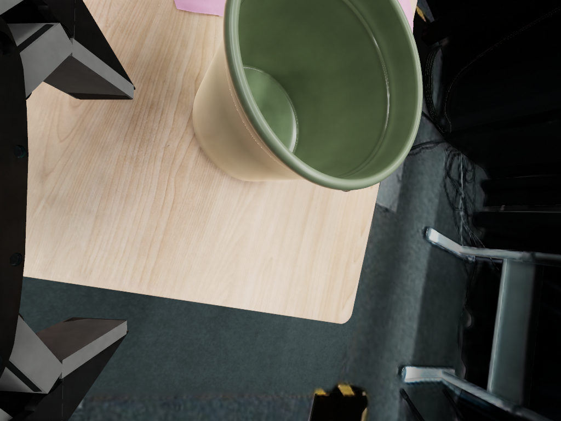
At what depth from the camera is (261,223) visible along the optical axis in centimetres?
43.4

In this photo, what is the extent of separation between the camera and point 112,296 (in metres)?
0.876

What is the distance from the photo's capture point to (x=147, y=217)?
354 mm

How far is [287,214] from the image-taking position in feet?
1.501

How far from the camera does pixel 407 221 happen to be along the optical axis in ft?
5.223

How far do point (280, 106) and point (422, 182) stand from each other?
1.462 meters

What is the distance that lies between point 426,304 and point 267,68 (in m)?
1.686

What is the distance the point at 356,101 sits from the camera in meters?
0.368

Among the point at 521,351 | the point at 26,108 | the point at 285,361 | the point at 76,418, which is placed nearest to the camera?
the point at 26,108

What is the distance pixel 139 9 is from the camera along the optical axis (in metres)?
0.352

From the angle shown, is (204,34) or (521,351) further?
(521,351)

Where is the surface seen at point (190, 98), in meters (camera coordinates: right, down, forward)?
(-0.117, -0.145, 0.383)

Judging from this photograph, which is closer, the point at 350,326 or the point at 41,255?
the point at 41,255

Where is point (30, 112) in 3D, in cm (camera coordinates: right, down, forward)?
(-25.5, -10.0, 29.9)

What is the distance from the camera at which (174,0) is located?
0.373m

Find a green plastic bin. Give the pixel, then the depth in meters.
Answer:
[351,124], 0.373 meters

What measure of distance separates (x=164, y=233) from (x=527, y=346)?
6.083 feet

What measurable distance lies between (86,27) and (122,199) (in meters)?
0.269
